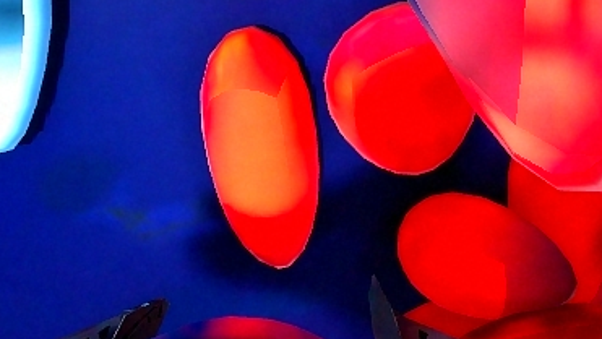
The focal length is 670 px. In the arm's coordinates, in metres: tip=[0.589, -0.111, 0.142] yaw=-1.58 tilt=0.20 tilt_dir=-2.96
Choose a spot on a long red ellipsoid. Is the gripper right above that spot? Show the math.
Long red ellipsoid: pixel (283, 182)
Spot straight below the gripper: (261, 179)
Gap right in the image ≈ 0.009 m
Gap up in the image ≈ -0.003 m
Image right, in the arm's axes = (cos(yaw), sin(yaw)) = (cos(-1.58), sin(-1.58)) = (-0.009, -1.000)
Image up, in the arm's axes = (-sin(yaw), cos(yaw)) = (1.000, -0.009)
Move = gap right × image right + gap up × image up = 0.009 × (-0.009, -1.000) + (-0.003) × (1.000, -0.009) = (-0.003, -0.009) m
Goal = tip + move = (0.589, -0.111) + (-0.003, -0.009) = (0.586, -0.120) m
Length of the move = √((-0.003)² + (-0.009)²) = 0.009 m
Lined up (within 0.02 m)? 0.009 < 0.02, so yes
